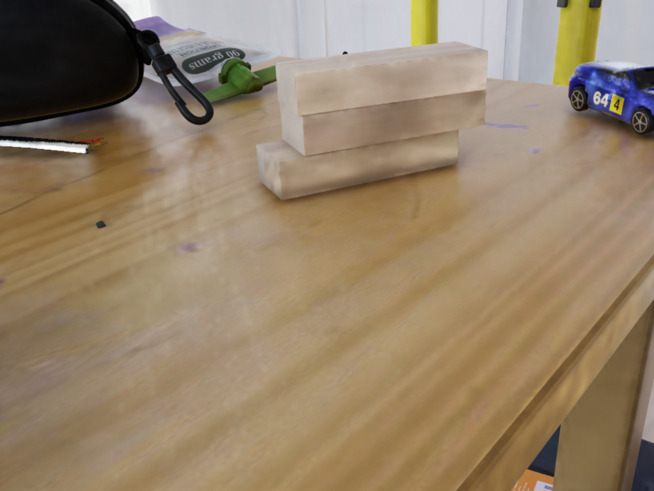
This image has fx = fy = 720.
[request] What depth does the camera see the thin strip at pixel <80, 148> at?
[reply] Looks like 32 cm.
[request] Give me the range from the camera to the spot at pixel <452, 460>.
[reply] I'd say 14 cm.
[request] Depth estimate for the blue toy car at pixel <633, 87>, please.
[reply] Somewhere near 31 cm.
[request] Report the point-to-point distance between the thin strip at pixel <80, 148> and the spot at pixel <426, 217>.
[reply] Best guess: 17 cm.
[request] Camera distance of the wooden block at pixel <375, 165>?
[reply] Maybe 27 cm.
[request] Depth of the spot at pixel <106, 289> from the viewer?
[reply] Estimated at 21 cm.
[request] What distance separates the spot at pixel <347, 361> from the camera?
[reply] About 17 cm from the camera.
